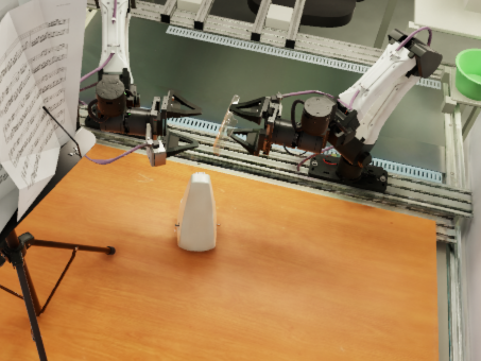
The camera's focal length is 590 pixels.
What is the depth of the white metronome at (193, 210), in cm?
132.0
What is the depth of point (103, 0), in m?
1.28
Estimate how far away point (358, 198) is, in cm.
151.8
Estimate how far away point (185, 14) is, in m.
1.96
